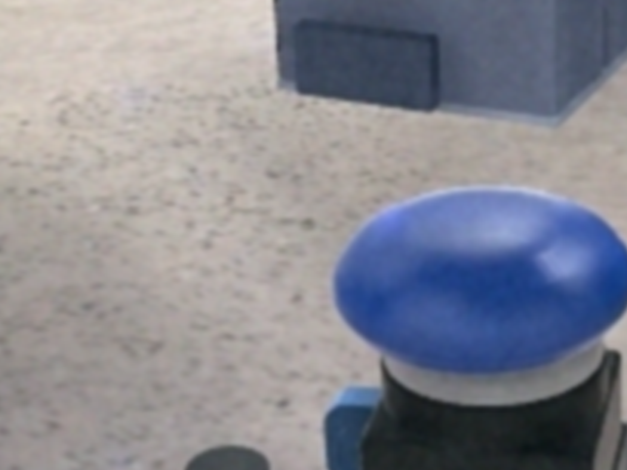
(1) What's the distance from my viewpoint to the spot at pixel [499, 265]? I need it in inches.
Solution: 11.7 in from the camera.
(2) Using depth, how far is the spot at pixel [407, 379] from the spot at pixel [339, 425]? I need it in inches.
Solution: My estimate is 1.0 in.
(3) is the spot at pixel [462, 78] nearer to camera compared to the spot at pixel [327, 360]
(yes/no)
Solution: Yes
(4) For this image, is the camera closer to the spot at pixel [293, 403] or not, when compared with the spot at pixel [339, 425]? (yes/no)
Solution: No
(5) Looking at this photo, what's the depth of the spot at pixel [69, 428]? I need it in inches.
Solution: Approximately 15.9 in.
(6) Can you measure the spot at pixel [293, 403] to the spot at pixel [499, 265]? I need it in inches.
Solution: About 4.6 in apart.
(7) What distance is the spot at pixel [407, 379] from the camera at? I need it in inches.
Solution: Looks like 12.1 in.
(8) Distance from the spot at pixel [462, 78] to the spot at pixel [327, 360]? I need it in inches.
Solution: Estimated: 5.9 in.
